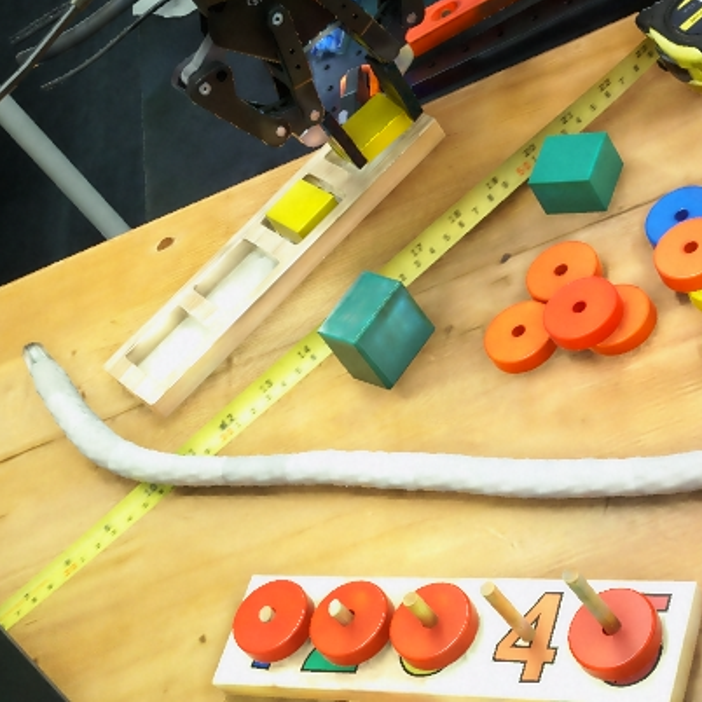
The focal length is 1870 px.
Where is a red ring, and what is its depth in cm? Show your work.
Position in the image: (633, 606)
Edges: (577, 661), (654, 607)
Apparent size = √((654 − 577)² + (661 − 607)²) = 94 px
Real size ≈ 3.6 cm
Distance = focal length × real size ÷ apparent size = 1870 × 3.6 ÷ 94 = 71.6 cm
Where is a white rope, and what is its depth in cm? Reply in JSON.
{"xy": [610, 477], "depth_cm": 77.8}
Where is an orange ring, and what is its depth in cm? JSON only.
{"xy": [507, 343], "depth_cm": 86.5}
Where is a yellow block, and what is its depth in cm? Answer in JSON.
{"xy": [365, 124], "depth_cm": 95.2}
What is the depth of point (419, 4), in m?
0.92
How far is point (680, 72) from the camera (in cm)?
92.4
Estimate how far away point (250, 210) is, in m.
1.04
